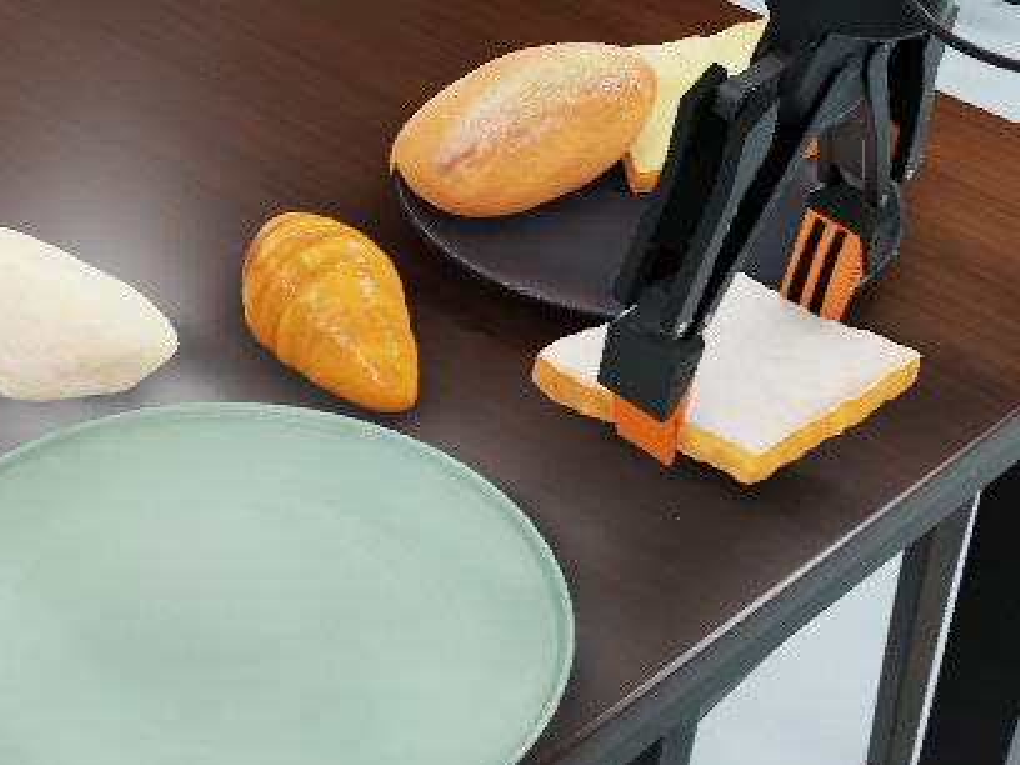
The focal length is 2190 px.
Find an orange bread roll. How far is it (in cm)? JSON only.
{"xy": [493, 116], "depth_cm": 105.6}
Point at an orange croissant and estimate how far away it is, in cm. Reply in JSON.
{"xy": [306, 266], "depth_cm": 96.6}
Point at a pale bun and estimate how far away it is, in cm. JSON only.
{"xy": [78, 318], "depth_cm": 93.0}
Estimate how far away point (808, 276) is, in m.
0.94
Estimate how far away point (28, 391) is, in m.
0.95
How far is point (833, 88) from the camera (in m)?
0.80
